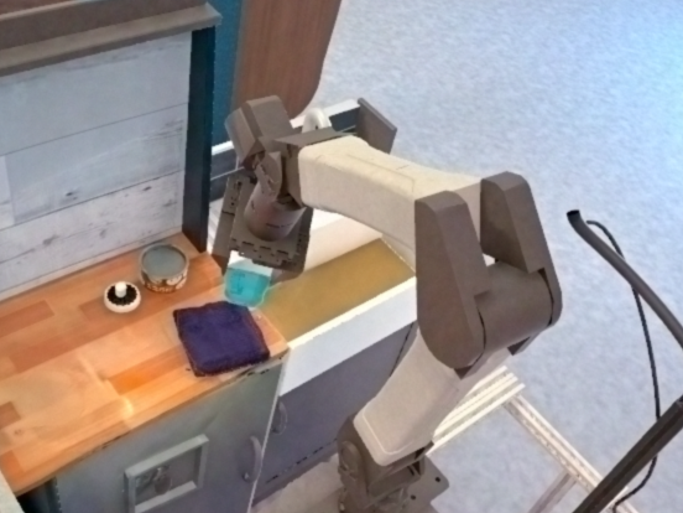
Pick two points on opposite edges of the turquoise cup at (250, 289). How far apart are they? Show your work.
Physical span ≈ 5.0 cm
Edges: (225, 284), (265, 292)
Apparent span = sqrt((265 - 225)^2 + (292 - 284)^2) = 41 px
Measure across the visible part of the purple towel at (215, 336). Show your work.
Physical span ≈ 10.3 cm
Edges: (183, 346), (258, 325)
Apparent span = sqrt((258 - 183)^2 + (346 - 325)^2) = 78 px
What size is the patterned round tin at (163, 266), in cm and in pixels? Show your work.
Physical span ≈ 7.1 cm
Edges: (163, 243), (163, 293)
Apparent span = 293 - 243 = 50 px
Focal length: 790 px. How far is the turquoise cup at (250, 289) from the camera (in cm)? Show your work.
Distance = focal length * physical span / apparent span = 790 * 5.0 / 41 = 96.3 cm
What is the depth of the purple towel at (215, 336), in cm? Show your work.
Distance = focal length * physical span / apparent span = 790 * 10.3 / 78 = 104.3 cm
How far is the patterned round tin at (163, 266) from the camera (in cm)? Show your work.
Distance = focal length * physical span / apparent span = 790 * 7.1 / 50 = 112.2 cm
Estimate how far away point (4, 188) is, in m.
0.88
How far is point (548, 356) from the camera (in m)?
1.81
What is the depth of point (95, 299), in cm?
102.5
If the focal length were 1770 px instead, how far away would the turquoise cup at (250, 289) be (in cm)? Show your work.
Distance = focal length * physical span / apparent span = 1770 * 5.0 / 41 = 215.9 cm
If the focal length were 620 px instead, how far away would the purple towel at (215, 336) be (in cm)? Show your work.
Distance = focal length * physical span / apparent span = 620 * 10.3 / 78 = 81.9 cm
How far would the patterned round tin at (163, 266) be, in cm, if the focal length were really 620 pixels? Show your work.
Distance = focal length * physical span / apparent span = 620 * 7.1 / 50 = 88.0 cm
